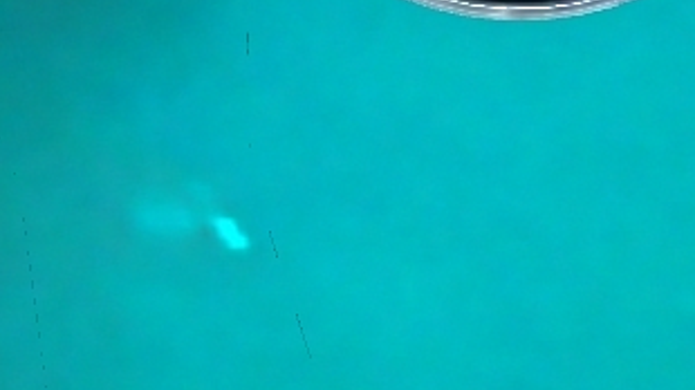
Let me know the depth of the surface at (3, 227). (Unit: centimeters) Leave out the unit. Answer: 21.7
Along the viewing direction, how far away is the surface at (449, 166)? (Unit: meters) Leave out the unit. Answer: 0.204
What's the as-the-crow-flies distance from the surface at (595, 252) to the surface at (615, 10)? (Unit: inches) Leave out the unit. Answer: 1.6
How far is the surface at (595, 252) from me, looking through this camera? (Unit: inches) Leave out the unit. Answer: 8.3
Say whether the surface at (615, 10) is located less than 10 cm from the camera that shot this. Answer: No
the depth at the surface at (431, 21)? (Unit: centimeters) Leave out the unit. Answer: 19.0
